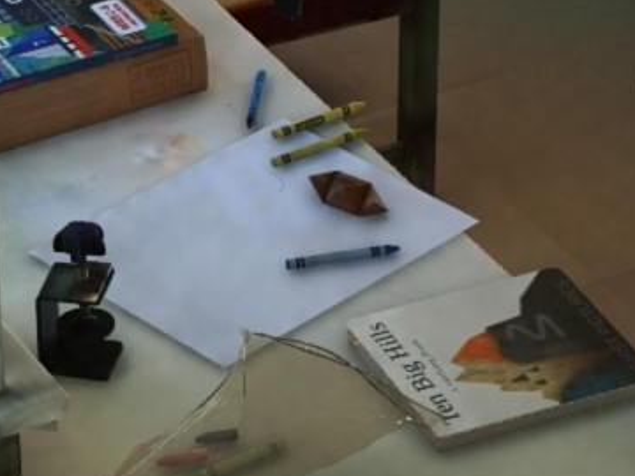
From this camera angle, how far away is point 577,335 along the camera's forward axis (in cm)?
280.3

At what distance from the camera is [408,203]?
9.762 ft

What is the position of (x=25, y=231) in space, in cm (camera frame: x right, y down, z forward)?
(-22.7, -0.5, 294.2)

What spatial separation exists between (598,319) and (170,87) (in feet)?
1.533

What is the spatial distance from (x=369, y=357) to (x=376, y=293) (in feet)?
0.330

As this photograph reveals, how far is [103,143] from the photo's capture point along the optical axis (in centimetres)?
305.0

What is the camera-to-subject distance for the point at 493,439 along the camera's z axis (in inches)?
107.08

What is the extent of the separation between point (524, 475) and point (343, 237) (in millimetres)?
327

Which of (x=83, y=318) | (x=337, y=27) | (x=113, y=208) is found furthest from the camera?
(x=337, y=27)

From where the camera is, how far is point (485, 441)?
271.8 cm

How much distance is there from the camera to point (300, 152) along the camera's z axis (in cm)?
302.4

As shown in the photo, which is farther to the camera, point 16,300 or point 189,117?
point 189,117

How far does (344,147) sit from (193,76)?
0.147 m

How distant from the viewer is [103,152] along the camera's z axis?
119.66 inches

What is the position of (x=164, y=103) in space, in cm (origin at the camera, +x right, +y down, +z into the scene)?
(-12.5, -11.1, 310.3)

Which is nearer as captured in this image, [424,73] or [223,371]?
[223,371]

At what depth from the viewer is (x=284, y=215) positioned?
9.707ft
